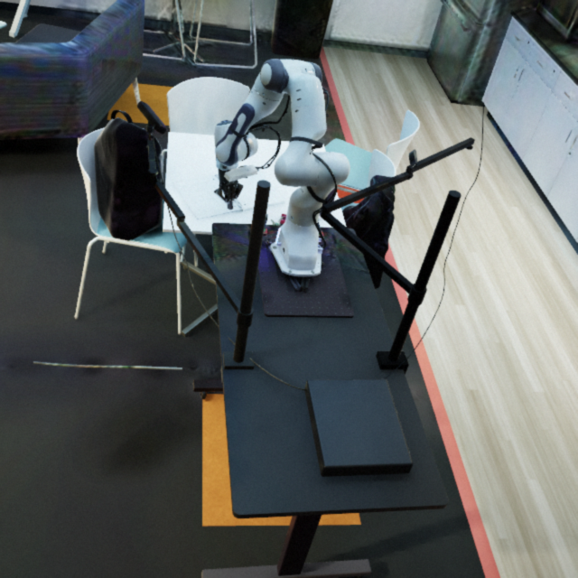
What is the distance between the camera and the black backpack at (113, 155)?

2.76 m.

What is the distance between the camera and point (171, 358)?

3.10 m.

What is the distance between the camera and point (410, 305)?

1.95 m.

What is the distance between the camera and point (36, 526)?

2.41 m.

What is the distance between the camera and point (200, 470)?

2.68 m.

What is the distance between the camera and point (38, 346)?

3.03 m.

Find the distance between point (104, 476) and the black backpack at (113, 155).

1.28 m.

What is the distance between the camera and point (104, 476)?

2.60 m.

